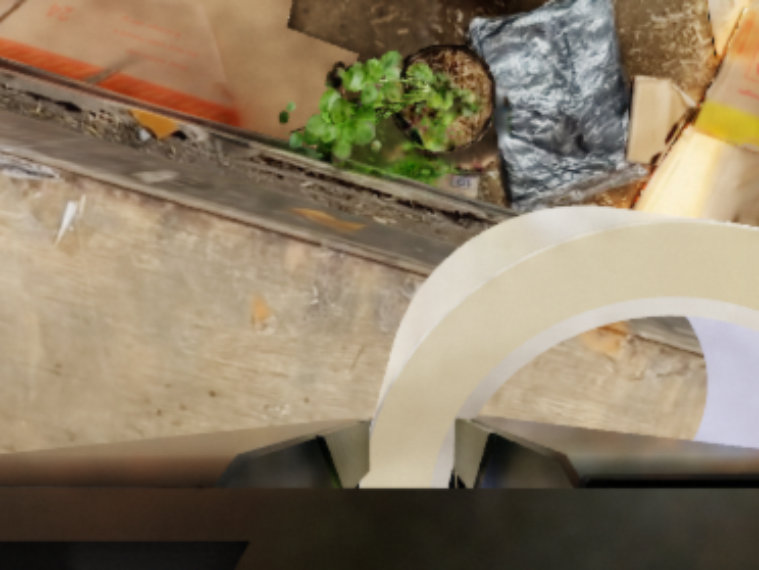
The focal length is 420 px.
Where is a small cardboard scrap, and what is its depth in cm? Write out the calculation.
Pixel: (655, 123)
Opposite edges: (656, 165), (664, 78)
Apparent span = sqrt((664 - 656)^2 + (165 - 78)^2) = 87 px
True span: about 9.2 cm
Depth = focal length * true span / apparent span = 420 * 9.2 / 87 = 44.4 cm
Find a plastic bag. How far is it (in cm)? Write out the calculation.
Pixel: (541, 160)
Opposite edges: (539, 8), (585, 191)
Apparent span = sqrt((585 - 539)^2 + (191 - 8)^2) = 189 px
True span: about 19.8 cm
Depth = focal length * true span / apparent span = 420 * 19.8 / 189 = 44.0 cm
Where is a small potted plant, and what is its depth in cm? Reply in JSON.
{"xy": [439, 111], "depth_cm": 37.4}
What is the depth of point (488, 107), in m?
0.375
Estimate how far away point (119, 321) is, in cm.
21.3
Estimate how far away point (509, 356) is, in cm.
7.3
